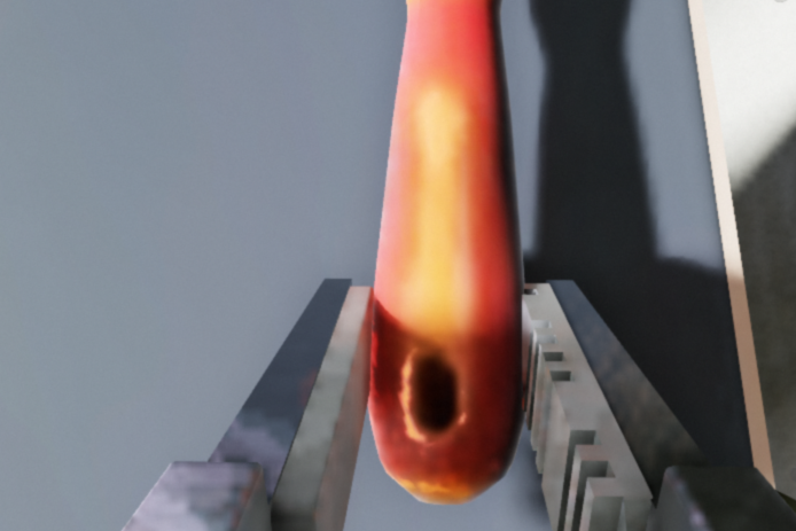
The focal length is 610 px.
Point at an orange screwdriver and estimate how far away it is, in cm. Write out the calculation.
Pixel: (423, 350)
Opposite edges: (383, 209), (519, 209)
Span in pixels = 519 - 383 = 136 px
Physical span ≈ 1.7 cm
Distance = focal length × physical span / span in pixels = 610 × 1.7 / 136 = 7.6 cm
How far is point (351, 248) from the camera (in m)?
0.121
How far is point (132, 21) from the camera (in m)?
0.124
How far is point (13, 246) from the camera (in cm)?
13.4
